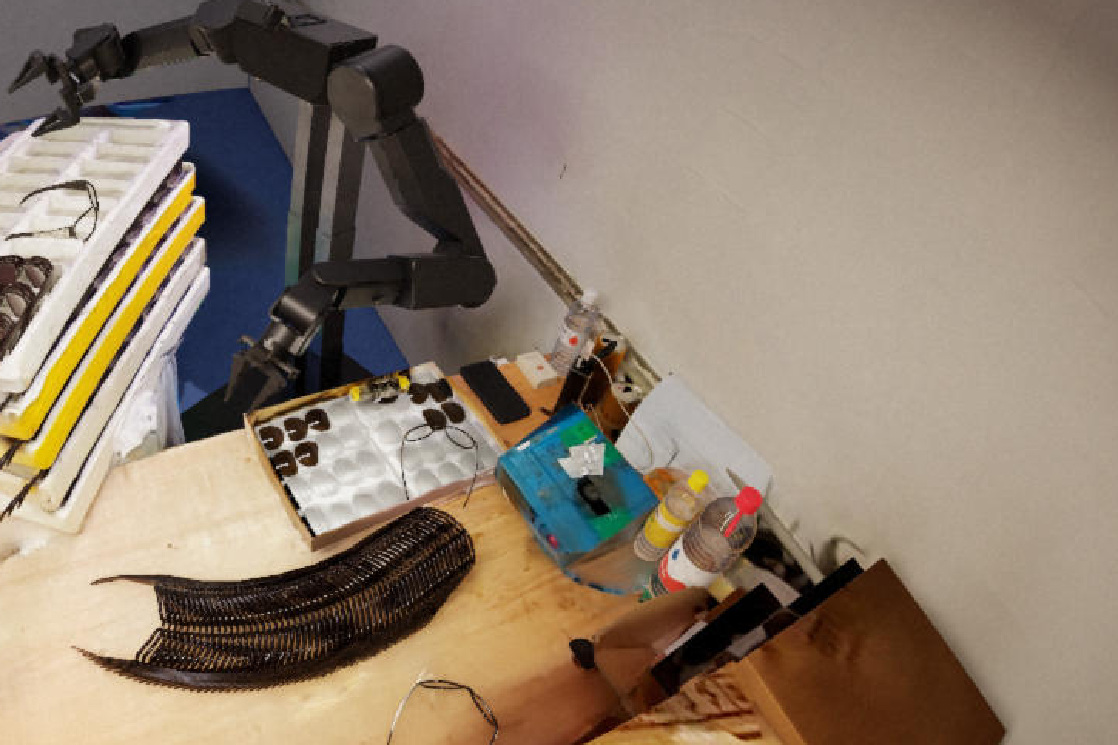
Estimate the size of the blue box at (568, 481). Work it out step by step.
True size ≈ 25.5 cm
Edges: (530, 433), (618, 543)
Apparent size = √((618 - 530)² + (543 - 433)²) = 141 px
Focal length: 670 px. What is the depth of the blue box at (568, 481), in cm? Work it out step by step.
Depth = focal length × true size / apparent size = 670 × 25.5 / 141 = 121.2 cm
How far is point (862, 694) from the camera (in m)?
0.761
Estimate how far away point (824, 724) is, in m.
0.716
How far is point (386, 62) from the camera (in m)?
0.886
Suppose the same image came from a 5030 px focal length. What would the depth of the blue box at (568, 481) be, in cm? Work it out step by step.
Depth = focal length × true size / apparent size = 5030 × 25.5 / 141 = 909.7 cm
